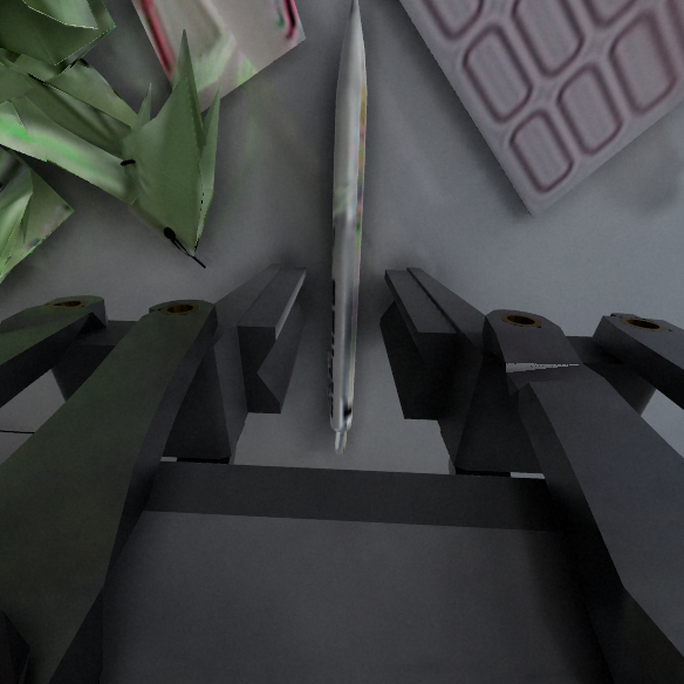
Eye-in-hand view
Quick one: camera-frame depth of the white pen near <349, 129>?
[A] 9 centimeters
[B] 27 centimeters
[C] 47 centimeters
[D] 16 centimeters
[A]
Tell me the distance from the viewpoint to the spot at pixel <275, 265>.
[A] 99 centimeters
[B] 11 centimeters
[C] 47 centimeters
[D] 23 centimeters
[B]
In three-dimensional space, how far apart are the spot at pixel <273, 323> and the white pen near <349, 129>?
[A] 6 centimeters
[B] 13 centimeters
[A]
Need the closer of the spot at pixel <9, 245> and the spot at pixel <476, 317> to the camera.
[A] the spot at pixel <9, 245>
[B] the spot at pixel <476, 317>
[B]
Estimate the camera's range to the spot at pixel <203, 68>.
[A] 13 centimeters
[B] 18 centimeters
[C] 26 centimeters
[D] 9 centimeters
[D]
